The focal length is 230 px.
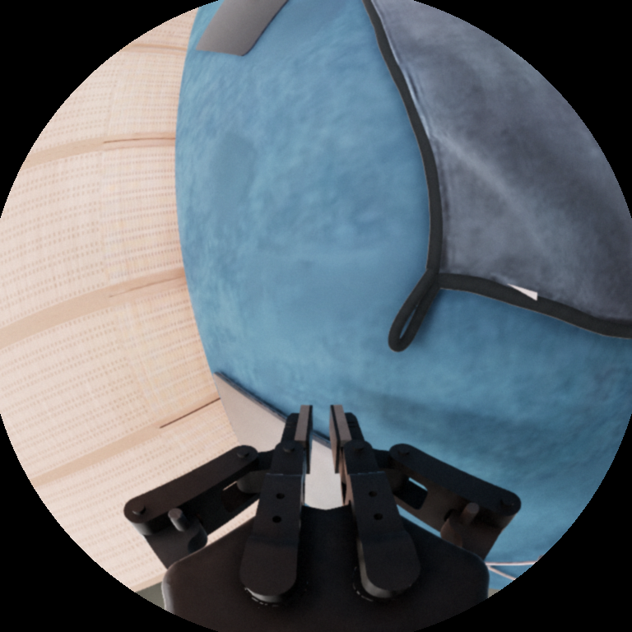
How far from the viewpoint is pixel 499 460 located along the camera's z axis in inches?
3.74

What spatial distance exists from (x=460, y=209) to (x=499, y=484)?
18.5 centimetres

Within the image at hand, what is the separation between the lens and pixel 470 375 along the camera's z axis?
0.337 ft

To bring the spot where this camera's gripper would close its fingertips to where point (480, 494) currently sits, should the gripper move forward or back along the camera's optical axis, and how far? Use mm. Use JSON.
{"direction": "back", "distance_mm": 76}

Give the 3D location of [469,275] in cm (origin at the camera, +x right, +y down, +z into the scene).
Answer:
(7.0, -1.9, 8.7)

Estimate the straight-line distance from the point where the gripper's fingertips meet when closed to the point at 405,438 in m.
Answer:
0.073

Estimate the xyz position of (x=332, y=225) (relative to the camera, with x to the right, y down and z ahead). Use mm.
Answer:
(10, -57, 134)

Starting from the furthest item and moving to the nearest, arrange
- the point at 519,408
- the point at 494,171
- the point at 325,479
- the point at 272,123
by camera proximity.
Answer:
the point at 325,479 > the point at 272,123 > the point at 519,408 > the point at 494,171

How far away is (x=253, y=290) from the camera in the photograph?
8.34 inches

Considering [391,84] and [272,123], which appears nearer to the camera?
[391,84]

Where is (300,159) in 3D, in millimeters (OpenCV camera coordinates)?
(-11, -108, 131)

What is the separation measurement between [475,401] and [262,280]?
0.187 metres

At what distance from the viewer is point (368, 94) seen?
85 mm

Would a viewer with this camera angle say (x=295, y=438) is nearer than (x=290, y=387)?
Yes

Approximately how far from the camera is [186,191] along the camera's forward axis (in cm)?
26.7

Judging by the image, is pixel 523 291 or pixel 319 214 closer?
pixel 523 291

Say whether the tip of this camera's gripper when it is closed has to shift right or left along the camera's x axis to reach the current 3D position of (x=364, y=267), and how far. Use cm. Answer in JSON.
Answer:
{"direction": "right", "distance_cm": 2.5}

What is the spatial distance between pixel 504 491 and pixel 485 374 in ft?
0.223

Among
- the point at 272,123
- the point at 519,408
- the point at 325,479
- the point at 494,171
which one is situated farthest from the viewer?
the point at 325,479

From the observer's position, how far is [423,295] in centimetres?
10.0

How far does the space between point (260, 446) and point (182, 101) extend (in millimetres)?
620

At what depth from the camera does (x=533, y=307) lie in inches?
2.69

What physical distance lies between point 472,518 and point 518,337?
8.4 centimetres

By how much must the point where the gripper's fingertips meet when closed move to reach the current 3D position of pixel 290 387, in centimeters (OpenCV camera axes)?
(-2.9, 1.0, 10.0)

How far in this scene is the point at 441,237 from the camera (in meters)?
0.090

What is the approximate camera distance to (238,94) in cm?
14.5

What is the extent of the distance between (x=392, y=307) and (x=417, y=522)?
24.6cm
